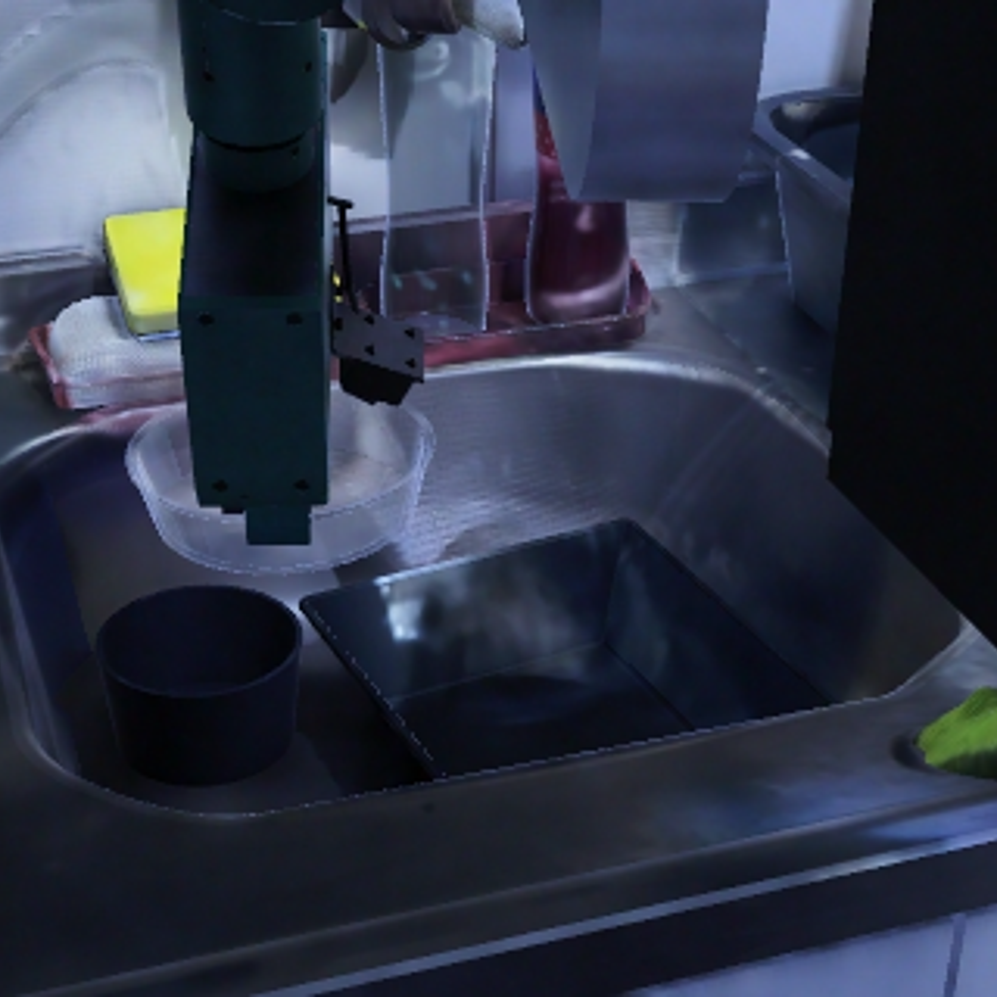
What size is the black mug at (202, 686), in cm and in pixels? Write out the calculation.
Real size ≈ 9.1 cm
Edges: (102, 686), (299, 686)
Size in the image = 299 - 102 = 197 px
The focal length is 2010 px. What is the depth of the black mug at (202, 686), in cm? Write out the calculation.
Depth = focal length · real size / size in the image = 2010 · 9.1 / 197 = 92.8 cm
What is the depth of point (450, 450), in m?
1.074
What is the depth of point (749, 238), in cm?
117.8
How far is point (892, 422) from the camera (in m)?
0.360
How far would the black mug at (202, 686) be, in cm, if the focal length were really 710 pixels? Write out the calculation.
Depth = focal length · real size / size in the image = 710 · 9.1 / 197 = 32.8 cm
